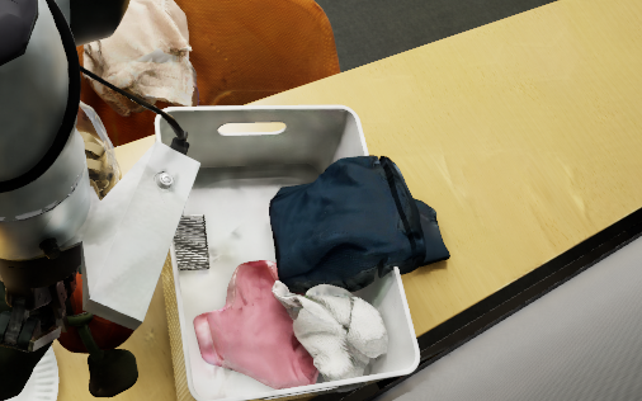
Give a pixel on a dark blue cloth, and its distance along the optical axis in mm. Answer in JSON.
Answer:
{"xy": [391, 229], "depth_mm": 892}

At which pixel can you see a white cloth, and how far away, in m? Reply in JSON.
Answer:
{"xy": [336, 347], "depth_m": 0.900}

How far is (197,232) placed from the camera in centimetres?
98.4

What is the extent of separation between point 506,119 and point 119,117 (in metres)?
0.715

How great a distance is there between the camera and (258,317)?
92.1 centimetres

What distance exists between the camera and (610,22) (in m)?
1.499

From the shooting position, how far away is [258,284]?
94.2 centimetres

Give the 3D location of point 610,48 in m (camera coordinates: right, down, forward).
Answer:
(0.609, -0.319, 1.461)

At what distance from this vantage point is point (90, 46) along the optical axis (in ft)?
3.430

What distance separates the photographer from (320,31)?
48.79 inches

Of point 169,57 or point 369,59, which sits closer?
point 169,57

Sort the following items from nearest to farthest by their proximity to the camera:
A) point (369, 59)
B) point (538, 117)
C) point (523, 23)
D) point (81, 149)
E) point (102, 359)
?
point (81, 149) → point (102, 359) → point (538, 117) → point (523, 23) → point (369, 59)

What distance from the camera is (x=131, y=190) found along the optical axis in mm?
463

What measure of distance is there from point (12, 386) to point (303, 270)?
418 mm

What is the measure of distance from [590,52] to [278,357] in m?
0.958

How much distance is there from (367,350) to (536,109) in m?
0.653

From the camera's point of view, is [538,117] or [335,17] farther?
[335,17]

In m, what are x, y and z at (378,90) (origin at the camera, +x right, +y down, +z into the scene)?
(0.102, -0.194, 1.212)

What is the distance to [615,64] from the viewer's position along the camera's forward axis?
1445 millimetres
